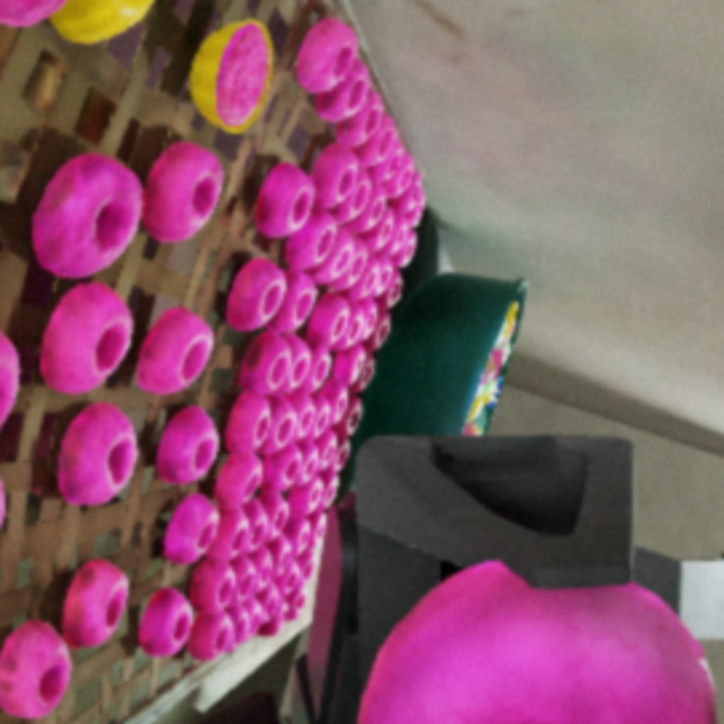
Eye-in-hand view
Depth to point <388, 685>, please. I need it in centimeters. 9.5 centimeters
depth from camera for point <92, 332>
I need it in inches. 12.7 inches
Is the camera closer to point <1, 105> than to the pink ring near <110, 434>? yes
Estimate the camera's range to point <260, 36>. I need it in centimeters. 36.9 centimeters
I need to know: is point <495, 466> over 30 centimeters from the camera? no
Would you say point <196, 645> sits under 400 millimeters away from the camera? no
